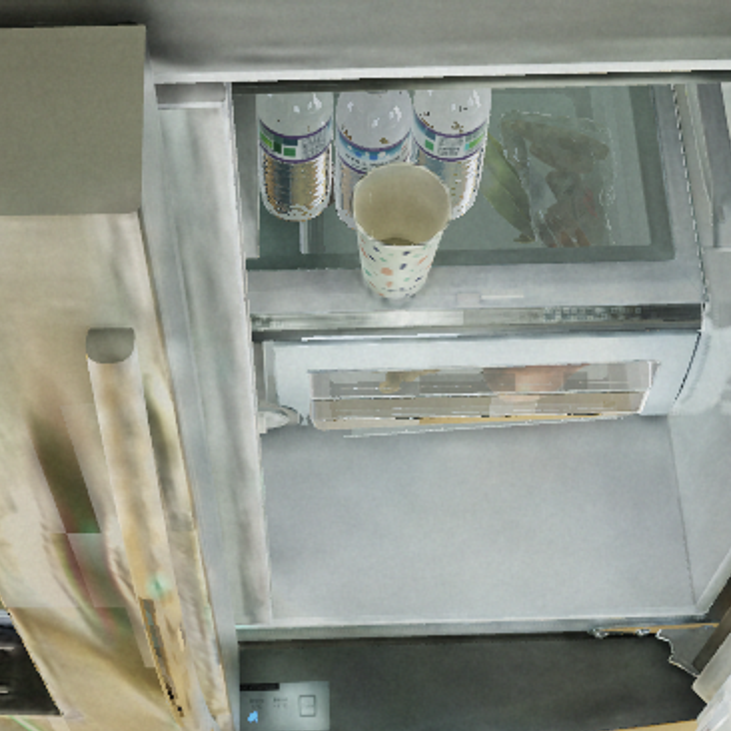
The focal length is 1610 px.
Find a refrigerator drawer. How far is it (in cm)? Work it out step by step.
Pixel: (560, 388)
Edges: (276, 389), (686, 378)
Span in the image = √((686 - 276)² + (389 - 378)²) = 410 px
Actual span ≈ 38.2 cm
Depth = focal length × actual span / span in the image = 1610 × 38.2 / 410 = 150.0 cm
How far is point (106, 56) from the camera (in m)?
0.712
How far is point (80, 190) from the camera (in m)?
0.681
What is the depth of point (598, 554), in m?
1.542
